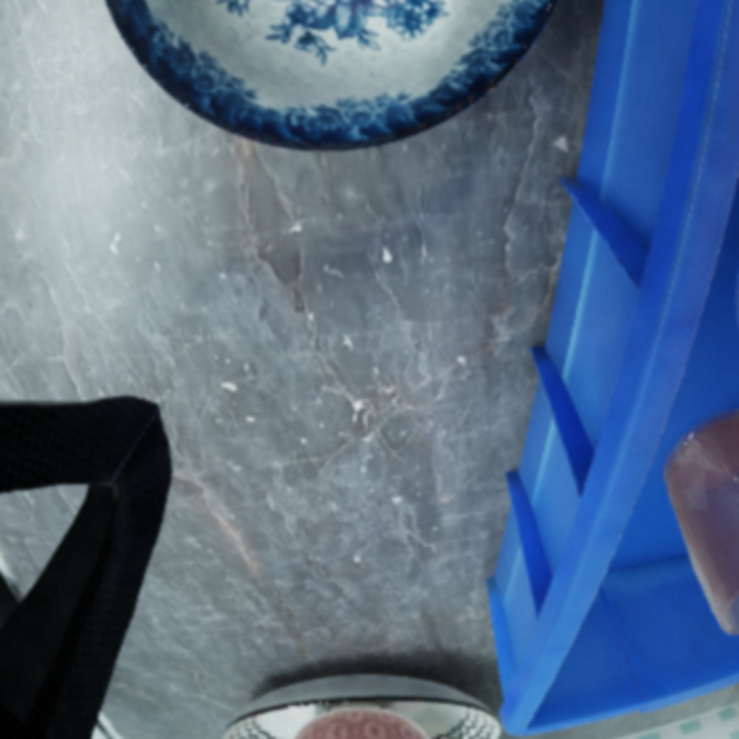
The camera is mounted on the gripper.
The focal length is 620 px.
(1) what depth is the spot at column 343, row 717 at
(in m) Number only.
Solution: 0.410
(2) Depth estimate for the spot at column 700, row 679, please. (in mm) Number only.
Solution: 286
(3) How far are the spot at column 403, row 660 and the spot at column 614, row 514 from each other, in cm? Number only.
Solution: 30.0
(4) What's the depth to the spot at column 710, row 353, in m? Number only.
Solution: 0.254
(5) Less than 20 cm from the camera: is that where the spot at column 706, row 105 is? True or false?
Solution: True.
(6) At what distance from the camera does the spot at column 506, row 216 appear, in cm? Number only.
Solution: 22.0
